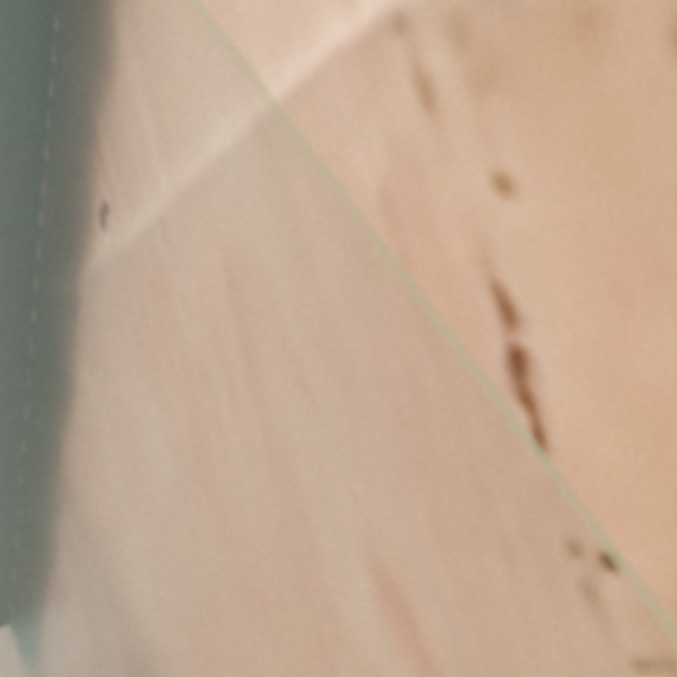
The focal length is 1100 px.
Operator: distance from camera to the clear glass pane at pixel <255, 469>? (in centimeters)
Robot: 17.7 centimeters
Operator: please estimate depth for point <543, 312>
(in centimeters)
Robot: 14.0 centimeters
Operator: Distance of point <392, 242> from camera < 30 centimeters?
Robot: yes
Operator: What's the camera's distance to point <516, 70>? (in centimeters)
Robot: 13.5 centimeters
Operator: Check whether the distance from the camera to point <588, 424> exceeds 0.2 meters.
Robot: no
